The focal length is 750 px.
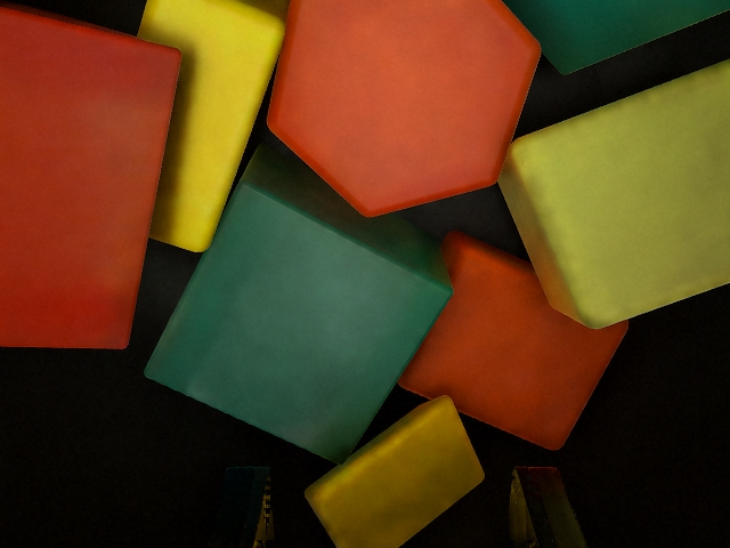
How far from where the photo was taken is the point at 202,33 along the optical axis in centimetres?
10.0

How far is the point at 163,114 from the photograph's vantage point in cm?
9.2

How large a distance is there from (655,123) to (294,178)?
0.057 meters

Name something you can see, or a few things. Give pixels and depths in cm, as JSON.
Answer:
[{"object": "small yellow block", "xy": [371, 478], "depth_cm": 12.0}, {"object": "green block", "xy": [343, 298], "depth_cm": 11.9}]

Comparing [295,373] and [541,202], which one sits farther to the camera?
[295,373]

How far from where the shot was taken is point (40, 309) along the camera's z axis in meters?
0.093

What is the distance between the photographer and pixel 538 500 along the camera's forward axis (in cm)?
10.9

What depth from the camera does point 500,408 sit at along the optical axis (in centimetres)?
13.3

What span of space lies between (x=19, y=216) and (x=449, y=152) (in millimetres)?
57

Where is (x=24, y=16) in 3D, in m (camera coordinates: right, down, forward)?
(-0.037, -0.028, 0.082)

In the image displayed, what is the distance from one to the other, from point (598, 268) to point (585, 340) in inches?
1.32

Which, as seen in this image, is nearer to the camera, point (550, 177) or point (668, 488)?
point (550, 177)

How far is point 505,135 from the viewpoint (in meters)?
0.106

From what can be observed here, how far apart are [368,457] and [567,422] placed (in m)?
0.038

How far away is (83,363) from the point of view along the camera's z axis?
140 millimetres

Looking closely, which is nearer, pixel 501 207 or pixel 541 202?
pixel 541 202

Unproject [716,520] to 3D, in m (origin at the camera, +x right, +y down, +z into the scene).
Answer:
(0.060, 0.042, 0.128)

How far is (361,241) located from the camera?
11.6cm
